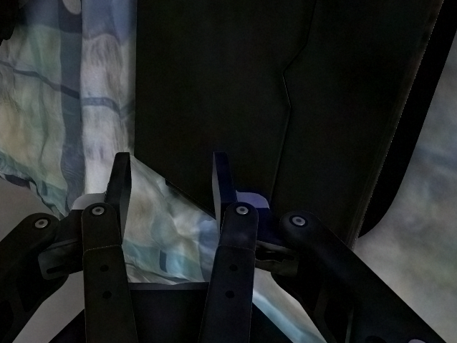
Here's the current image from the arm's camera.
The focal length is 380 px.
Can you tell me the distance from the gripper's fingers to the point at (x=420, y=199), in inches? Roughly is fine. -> The point at (x=420, y=199) lies roughly 6in from the fingertips.
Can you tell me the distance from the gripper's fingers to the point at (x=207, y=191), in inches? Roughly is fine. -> The point at (x=207, y=191) lies roughly 6in from the fingertips.
